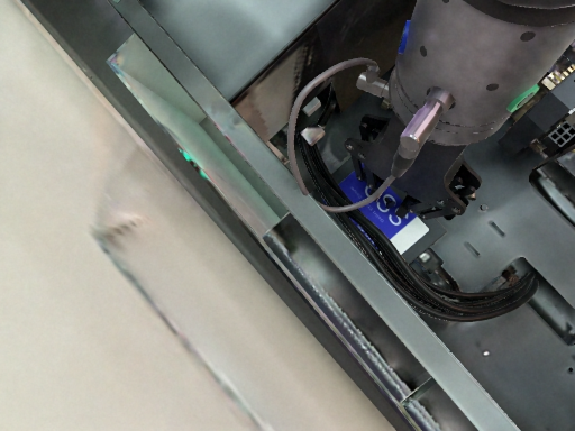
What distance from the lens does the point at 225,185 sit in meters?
0.297

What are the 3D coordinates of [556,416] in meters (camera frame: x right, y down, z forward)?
(0.204, 0.153, 0.328)

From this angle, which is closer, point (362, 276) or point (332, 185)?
point (362, 276)

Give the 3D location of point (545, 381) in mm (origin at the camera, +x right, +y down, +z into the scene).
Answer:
(197, 127, 332)

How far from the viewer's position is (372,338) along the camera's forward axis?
231 millimetres

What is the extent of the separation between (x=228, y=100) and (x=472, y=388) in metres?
0.185

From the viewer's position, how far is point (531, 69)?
150 mm

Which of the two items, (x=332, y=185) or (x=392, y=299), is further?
(x=332, y=185)

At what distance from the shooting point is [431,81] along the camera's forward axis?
0.557 ft

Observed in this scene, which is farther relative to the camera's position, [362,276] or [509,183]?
[509,183]

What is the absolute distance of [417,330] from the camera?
0.198 meters

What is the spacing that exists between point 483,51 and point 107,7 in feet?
1.465

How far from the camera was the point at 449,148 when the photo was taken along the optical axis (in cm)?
23.1

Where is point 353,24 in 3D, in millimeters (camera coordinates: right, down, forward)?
(40, -115, 261)

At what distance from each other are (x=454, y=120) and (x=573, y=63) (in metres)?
0.221

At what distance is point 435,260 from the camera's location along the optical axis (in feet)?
1.145

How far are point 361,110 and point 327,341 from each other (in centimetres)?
20.7

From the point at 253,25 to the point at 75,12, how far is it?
341 millimetres

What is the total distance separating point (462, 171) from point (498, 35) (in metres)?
0.152

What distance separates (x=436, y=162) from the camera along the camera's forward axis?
0.815ft

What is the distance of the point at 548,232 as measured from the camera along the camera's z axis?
34.0 cm

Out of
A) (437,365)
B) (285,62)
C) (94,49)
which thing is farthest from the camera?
(94,49)

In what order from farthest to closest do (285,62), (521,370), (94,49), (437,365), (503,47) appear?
(94,49) → (521,370) → (285,62) → (437,365) → (503,47)
